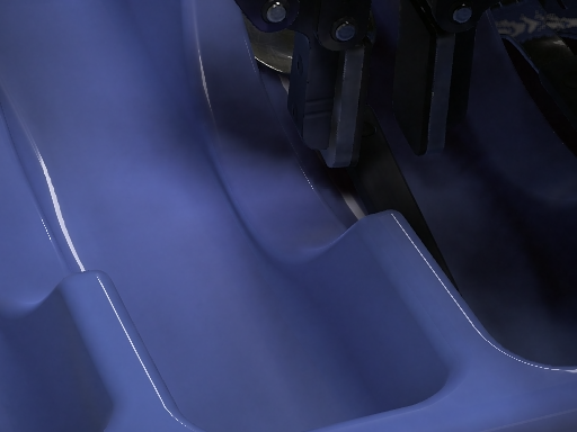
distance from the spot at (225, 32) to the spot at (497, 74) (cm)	7.4
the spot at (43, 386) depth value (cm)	47.8
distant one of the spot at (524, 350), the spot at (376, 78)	spot at (376, 78)
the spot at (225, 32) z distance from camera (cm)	57.3
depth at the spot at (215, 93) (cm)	56.8
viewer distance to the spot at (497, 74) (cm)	58.9
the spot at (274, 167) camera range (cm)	55.8
